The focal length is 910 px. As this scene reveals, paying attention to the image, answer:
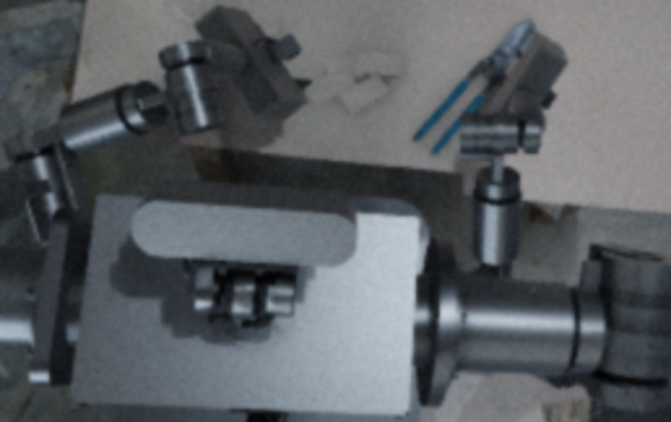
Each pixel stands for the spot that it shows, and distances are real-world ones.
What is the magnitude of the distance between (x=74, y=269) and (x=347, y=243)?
12.61 inches

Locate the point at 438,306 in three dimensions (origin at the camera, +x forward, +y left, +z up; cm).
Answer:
(83.4, -9.5, -8.6)

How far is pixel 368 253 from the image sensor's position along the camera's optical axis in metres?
0.819

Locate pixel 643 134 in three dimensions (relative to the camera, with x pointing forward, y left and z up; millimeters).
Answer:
(1426, -499, 124)

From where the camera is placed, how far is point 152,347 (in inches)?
31.47

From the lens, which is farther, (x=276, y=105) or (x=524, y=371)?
(x=276, y=105)

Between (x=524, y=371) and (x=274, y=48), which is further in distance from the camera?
(x=274, y=48)

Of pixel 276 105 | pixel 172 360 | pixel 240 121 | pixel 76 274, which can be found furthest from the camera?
pixel 240 121

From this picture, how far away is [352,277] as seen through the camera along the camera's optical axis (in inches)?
32.08

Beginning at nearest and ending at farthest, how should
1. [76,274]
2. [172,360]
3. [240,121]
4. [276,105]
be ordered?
1. [172,360]
2. [76,274]
3. [276,105]
4. [240,121]

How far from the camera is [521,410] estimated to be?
6.874 ft

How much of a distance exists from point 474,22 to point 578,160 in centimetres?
27.9

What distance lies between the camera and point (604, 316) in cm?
89.1

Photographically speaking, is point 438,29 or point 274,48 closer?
point 274,48

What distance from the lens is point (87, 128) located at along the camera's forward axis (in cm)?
109.8

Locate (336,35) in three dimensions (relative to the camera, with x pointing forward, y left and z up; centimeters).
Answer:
(142.9, -0.4, 27.5)

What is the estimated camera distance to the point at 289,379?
2.619 feet

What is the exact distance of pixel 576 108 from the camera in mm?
1429

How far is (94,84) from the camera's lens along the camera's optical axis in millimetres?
1378

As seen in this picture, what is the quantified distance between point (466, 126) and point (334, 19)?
43.9cm

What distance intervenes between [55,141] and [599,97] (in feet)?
2.685

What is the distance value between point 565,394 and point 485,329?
1.340m

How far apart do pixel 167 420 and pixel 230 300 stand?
107.8cm
